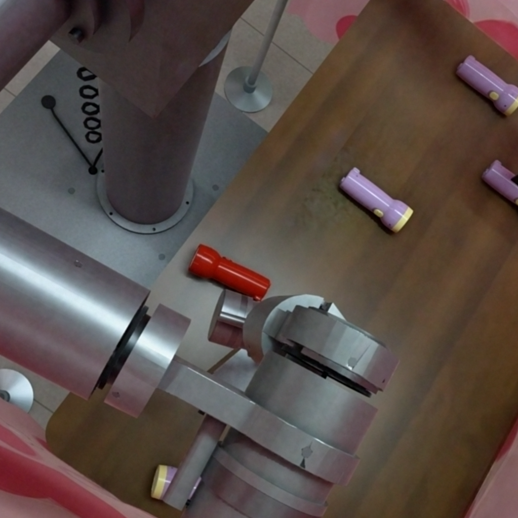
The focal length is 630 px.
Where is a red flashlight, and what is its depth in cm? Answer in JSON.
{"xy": [241, 277], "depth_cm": 92.4}
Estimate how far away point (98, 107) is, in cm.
106.8
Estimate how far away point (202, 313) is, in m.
0.941
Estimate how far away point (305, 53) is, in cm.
188.1
